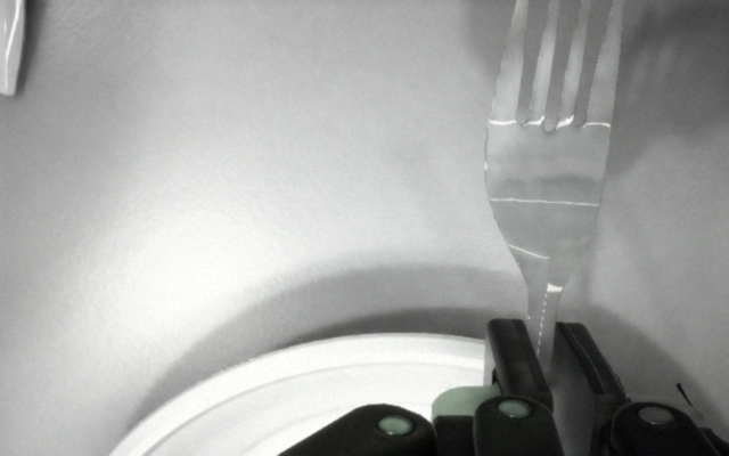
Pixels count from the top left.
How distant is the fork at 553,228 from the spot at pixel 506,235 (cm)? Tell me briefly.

Just about 0.9 cm.

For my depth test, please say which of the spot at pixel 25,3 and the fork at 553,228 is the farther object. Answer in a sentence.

The spot at pixel 25,3 is the farther one.

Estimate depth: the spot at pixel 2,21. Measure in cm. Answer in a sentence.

I'd say 22.8 cm.

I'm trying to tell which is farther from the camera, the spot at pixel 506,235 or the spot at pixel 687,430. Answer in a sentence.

That would be the spot at pixel 506,235.

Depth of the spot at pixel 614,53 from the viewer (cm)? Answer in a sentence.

It's about 15.0 cm away.

